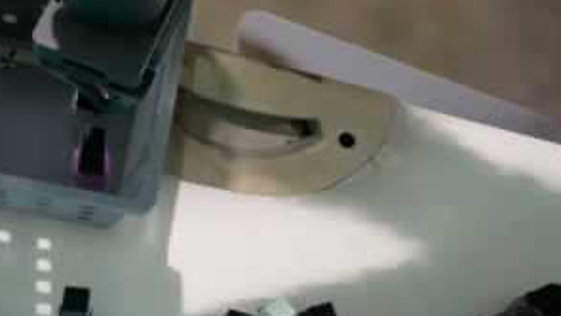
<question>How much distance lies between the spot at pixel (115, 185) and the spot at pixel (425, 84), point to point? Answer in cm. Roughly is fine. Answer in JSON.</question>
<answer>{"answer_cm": 70}</answer>
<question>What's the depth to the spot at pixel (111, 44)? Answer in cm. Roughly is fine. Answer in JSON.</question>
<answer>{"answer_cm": 53}</answer>
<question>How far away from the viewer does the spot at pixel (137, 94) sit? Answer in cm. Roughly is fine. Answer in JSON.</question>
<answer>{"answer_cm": 55}</answer>
